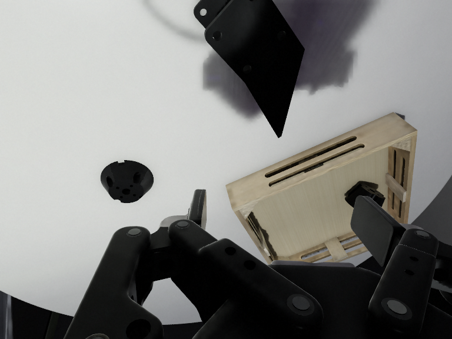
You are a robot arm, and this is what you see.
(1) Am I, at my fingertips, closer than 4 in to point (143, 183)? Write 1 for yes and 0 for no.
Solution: 0
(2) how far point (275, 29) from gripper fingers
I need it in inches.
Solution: 5.4 in
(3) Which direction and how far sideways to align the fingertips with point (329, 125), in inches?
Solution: 4.8 in to the right
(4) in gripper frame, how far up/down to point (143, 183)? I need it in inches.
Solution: 3.0 in down
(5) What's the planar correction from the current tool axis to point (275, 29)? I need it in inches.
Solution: 0.3 in to the right, 4.1 in up
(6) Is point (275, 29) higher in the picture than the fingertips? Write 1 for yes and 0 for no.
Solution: 1
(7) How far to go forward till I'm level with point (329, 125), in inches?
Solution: 9.8 in
